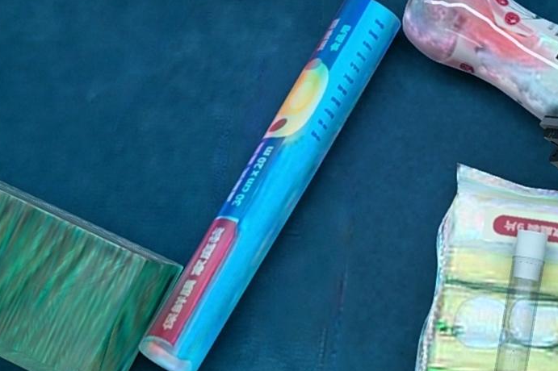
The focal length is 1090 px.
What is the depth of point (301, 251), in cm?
79.7
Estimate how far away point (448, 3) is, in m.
0.743
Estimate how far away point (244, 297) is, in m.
0.797
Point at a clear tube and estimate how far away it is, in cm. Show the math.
Location: (518, 287)
Opposite edges: (500, 330), (532, 335)
Apparent size = √((532 − 500)² + (335 − 330)²) = 32 px
Real size ≈ 2.0 cm
Depth = focal length × real size / apparent size = 1090 × 2.0 / 32 = 68.1 cm
